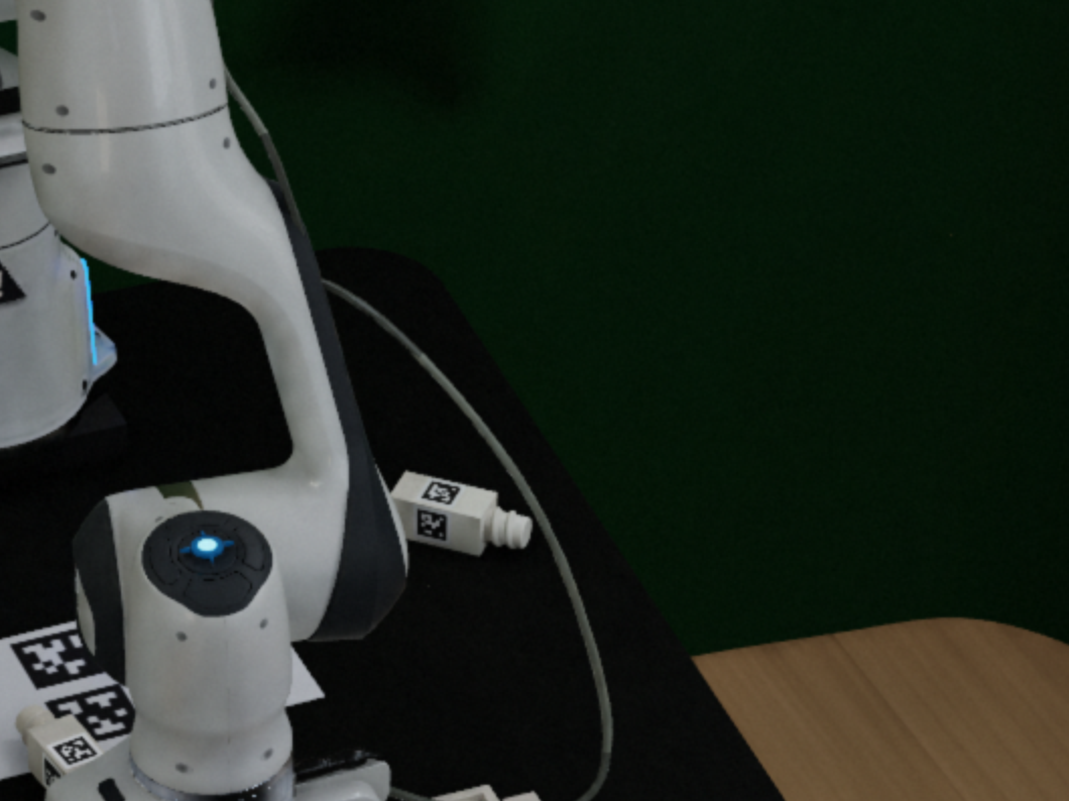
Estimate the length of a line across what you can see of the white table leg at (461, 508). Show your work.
Actual span ≈ 4.1 cm
Opposite edges: (452, 550), (467, 486)
Span in pixels = √((467 − 452)² + (550 − 486)²) = 66 px
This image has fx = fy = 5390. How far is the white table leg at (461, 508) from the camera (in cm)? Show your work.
Depth = focal length × actual span / span in pixels = 5390 × 4.1 / 66 = 334.8 cm
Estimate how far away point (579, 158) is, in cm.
413.8
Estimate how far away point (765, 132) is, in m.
4.208
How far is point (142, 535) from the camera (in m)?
2.878
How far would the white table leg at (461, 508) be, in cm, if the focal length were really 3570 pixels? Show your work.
Depth = focal length × actual span / span in pixels = 3570 × 4.1 / 66 = 221.8 cm
